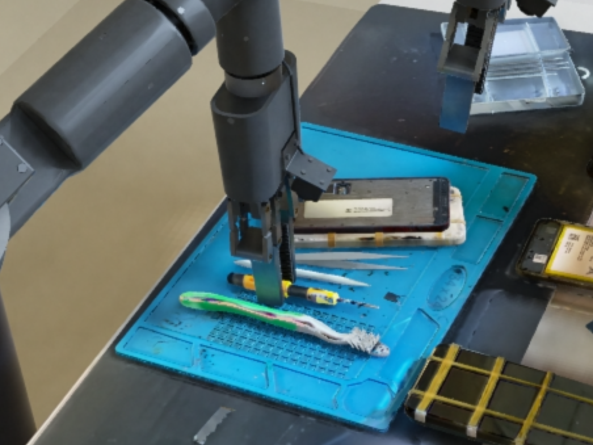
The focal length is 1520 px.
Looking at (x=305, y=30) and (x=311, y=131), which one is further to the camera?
(x=305, y=30)

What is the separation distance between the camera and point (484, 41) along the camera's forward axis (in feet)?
3.65

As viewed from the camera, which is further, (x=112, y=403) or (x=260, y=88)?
(x=112, y=403)

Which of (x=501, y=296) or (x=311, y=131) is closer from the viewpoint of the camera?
(x=501, y=296)

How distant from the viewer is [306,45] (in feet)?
9.74

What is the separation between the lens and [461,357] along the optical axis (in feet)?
3.77

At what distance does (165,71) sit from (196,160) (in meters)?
1.76

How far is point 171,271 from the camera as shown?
1.29m

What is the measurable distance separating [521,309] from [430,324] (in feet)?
0.25

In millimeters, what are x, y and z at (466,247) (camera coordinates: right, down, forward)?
(142, 21, 1278)

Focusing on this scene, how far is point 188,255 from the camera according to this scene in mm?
1302

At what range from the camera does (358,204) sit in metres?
1.30

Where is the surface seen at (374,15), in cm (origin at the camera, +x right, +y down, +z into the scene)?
(8.1, -21.6, 158.4)

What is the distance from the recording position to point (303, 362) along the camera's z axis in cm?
118.5

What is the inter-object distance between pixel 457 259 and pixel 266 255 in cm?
19.0

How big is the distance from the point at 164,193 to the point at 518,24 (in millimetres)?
1194

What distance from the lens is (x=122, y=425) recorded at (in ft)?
3.77
